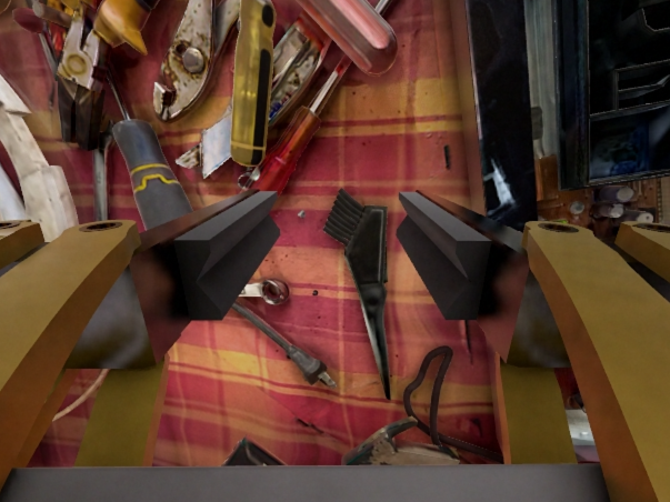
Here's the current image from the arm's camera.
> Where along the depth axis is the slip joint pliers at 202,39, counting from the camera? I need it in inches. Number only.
7.4
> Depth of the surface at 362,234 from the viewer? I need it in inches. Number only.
7.8
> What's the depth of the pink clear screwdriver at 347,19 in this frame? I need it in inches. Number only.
5.6
